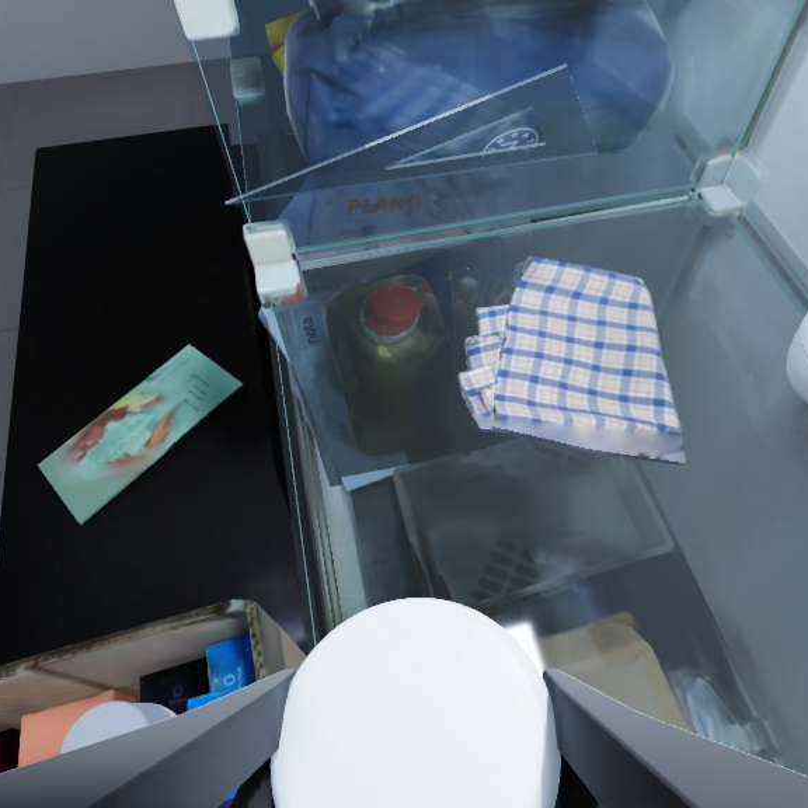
Quick one: is the blue checked cloth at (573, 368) leftward of the tool tip? (yes/no)
No.
Would the gripper still be short of the blue checked cloth after advancing 10 cm in the direction it points? (yes/no)
Yes.
In the image, to point at the blue checked cloth, up or down for the end effector?
up
